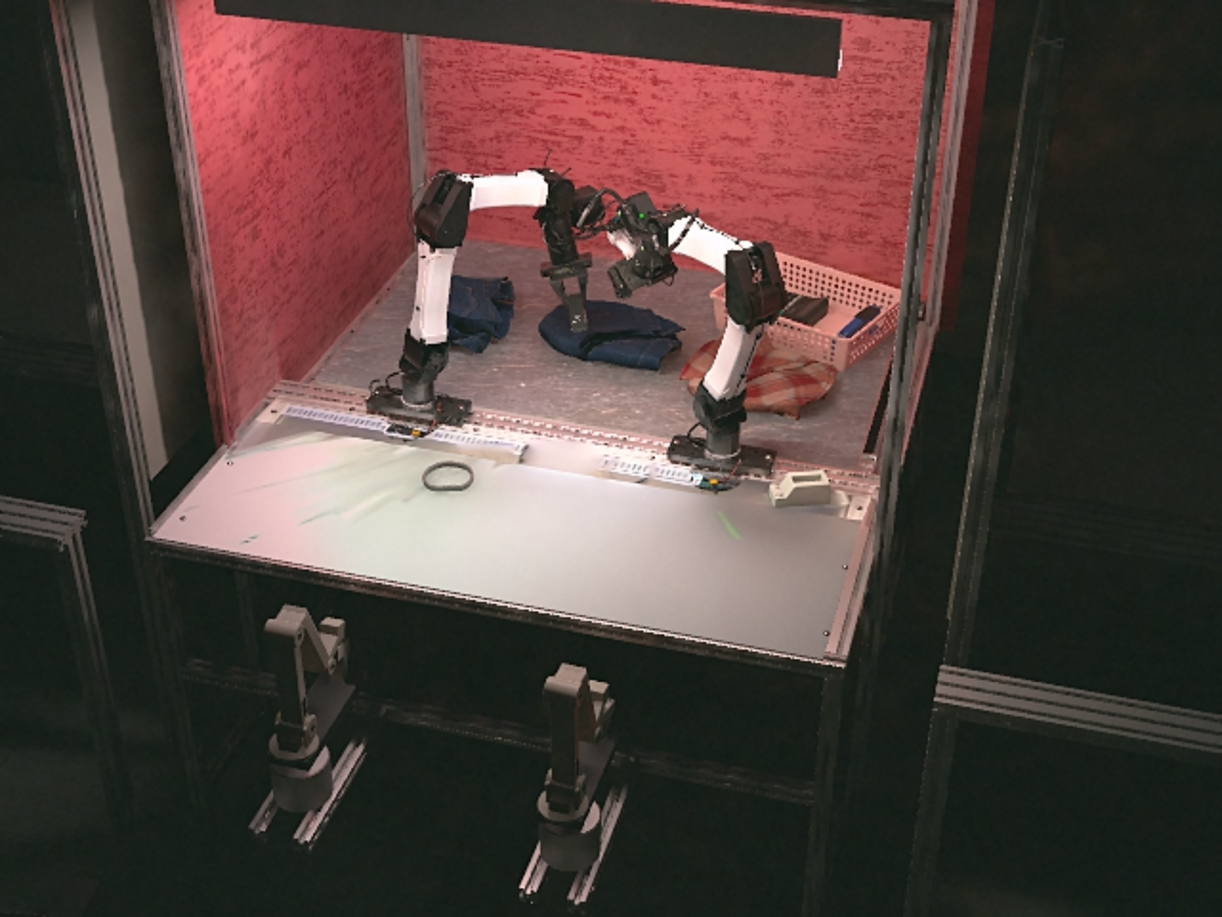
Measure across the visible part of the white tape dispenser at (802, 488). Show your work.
Physical size ≈ 10.9 cm
Edges: (769, 491), (830, 487)
Size in pixels = √((830 − 769)² + (491 − 487)²) = 61 px
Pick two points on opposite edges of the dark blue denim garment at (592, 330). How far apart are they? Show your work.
Physical size ≈ 30.6 cm
Edges: (538, 323), (683, 343)
Size in pixels = √((683 − 538)² + (343 − 323)²) = 146 px
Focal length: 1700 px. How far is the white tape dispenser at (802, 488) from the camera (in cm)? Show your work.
Distance from the camera = focal length × physical size ÷ size in pixels = 1700 × 10.9 ÷ 61 = 303.8 cm
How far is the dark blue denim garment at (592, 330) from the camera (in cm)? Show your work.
Distance from the camera = focal length × physical size ÷ size in pixels = 1700 × 30.6 ÷ 146 = 356.3 cm
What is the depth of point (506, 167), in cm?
388.5
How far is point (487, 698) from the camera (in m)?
3.774
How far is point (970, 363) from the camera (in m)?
5.023
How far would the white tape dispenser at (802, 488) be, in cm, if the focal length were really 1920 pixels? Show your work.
Distance from the camera = focal length × physical size ÷ size in pixels = 1920 × 10.9 ÷ 61 = 343.1 cm
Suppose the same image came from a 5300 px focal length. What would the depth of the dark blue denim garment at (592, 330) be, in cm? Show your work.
Distance from the camera = focal length × physical size ÷ size in pixels = 5300 × 30.6 ÷ 146 = 1110.8 cm
